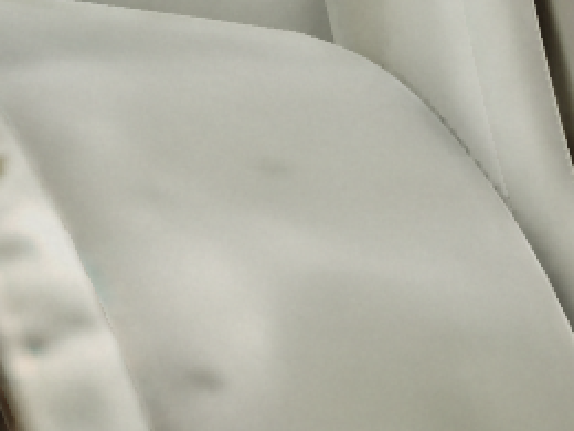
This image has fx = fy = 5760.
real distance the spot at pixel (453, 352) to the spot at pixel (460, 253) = 0.5 inches
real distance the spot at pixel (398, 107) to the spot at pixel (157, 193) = 1.6 inches
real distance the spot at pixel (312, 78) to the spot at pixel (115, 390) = 2.7 inches
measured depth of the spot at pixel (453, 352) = 21.7 inches
